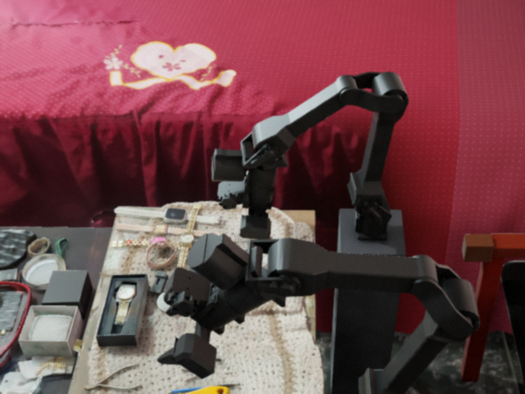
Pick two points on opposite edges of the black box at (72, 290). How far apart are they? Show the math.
Real span ≈ 9.3 cm
Endpoints: (48, 282), (90, 296)
Apparent span = √((90 − 48)² + (296 − 282)²) = 44 px
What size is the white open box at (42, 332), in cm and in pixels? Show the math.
Real span ≈ 11.8 cm
Endpoints: (21, 332), (81, 332)
Apparent span = 81 − 21 = 60 px
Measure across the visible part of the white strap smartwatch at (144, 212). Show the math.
Real span ≈ 17.9 cm
Endpoints: (114, 210), (190, 216)
Apparent span = √((190 − 114)² + (216 − 210)²) = 76 px
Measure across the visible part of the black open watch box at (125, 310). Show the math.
Real span ≈ 8.1 cm
Endpoints: (103, 306), (143, 314)
Apparent span = √((143 − 103)² + (314 − 306)²) = 41 px
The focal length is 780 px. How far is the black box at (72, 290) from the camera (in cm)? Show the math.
Depth = focal length × real span / apparent span = 780 × 9.3 / 44 = 164.9 cm
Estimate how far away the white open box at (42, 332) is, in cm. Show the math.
Depth = focal length × real span / apparent span = 780 × 11.8 / 60 = 153.4 cm
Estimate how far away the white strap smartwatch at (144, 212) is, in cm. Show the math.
Depth = focal length × real span / apparent span = 780 × 17.9 / 76 = 183.7 cm
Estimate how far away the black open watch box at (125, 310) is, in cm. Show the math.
Depth = focal length × real span / apparent span = 780 × 8.1 / 41 = 154.1 cm
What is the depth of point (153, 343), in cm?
150.6
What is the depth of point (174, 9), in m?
2.256
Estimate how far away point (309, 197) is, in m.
1.855
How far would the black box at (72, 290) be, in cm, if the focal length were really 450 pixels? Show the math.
Depth = focal length × real span / apparent span = 450 × 9.3 / 44 = 95.1 cm
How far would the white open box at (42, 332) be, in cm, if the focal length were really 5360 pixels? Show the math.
Depth = focal length × real span / apparent span = 5360 × 11.8 / 60 = 1054.1 cm
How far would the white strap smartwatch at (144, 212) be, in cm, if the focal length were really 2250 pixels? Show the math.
Depth = focal length × real span / apparent span = 2250 × 17.9 / 76 = 529.9 cm
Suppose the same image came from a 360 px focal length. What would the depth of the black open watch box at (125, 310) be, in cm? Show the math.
Depth = focal length × real span / apparent span = 360 × 8.1 / 41 = 71.1 cm
